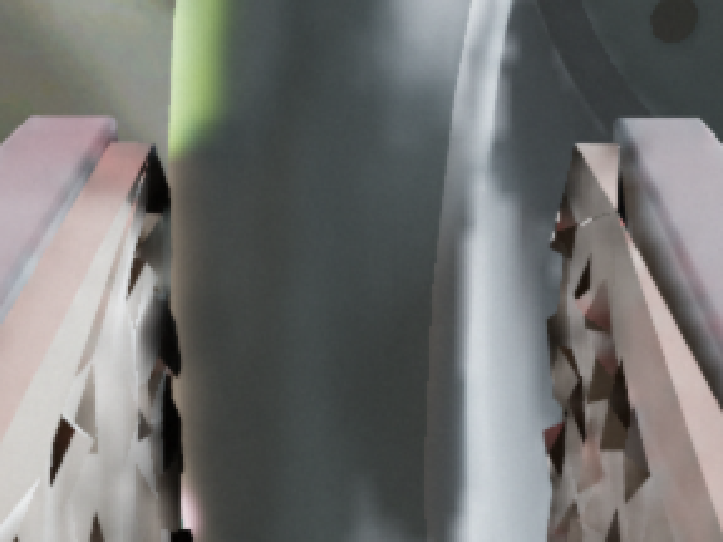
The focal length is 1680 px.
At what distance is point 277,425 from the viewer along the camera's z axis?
0.073m

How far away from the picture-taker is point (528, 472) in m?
0.152

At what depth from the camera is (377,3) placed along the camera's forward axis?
0.066m

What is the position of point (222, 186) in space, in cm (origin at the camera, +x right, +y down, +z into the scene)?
(-0.6, -0.3, 7.0)

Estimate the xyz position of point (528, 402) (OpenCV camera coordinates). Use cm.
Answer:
(1.6, 1.3, 16.4)

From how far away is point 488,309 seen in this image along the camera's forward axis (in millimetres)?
147

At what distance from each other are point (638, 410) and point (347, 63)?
0.020 meters

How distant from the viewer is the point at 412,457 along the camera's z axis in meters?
0.077

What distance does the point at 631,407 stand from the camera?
57 millimetres

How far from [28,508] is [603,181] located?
31 mm

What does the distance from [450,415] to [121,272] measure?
0.023 m

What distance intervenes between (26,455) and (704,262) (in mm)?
25

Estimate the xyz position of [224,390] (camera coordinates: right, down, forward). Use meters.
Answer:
(-0.006, 0.005, 0.074)

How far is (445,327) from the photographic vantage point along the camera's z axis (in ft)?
0.256

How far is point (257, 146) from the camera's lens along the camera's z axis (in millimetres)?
68

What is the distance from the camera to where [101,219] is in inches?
2.61
